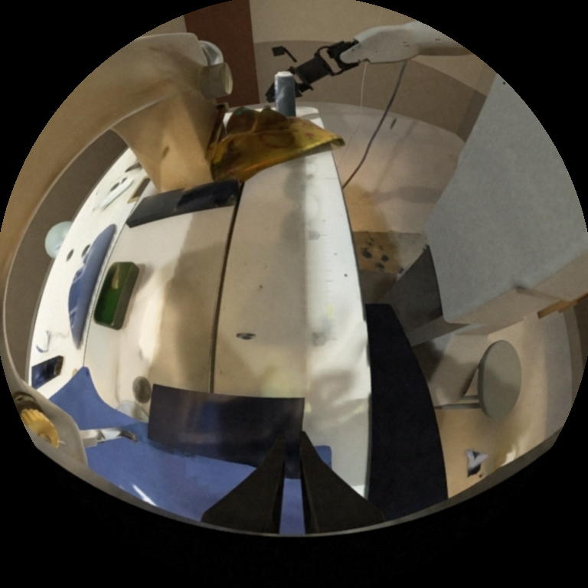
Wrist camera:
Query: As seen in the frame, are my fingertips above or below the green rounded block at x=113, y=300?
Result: Below
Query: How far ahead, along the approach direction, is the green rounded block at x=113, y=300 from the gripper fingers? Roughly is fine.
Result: Roughly 6 cm
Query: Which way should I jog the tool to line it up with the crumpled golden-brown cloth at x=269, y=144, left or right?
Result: Left
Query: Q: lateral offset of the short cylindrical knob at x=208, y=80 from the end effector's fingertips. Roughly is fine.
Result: Left by 10 cm
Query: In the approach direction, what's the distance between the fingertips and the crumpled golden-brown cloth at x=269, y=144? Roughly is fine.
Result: Roughly 16 cm
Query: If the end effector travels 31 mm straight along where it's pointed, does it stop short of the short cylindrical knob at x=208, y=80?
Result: Yep
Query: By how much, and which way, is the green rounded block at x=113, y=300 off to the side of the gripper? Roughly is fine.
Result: Left by 18 cm
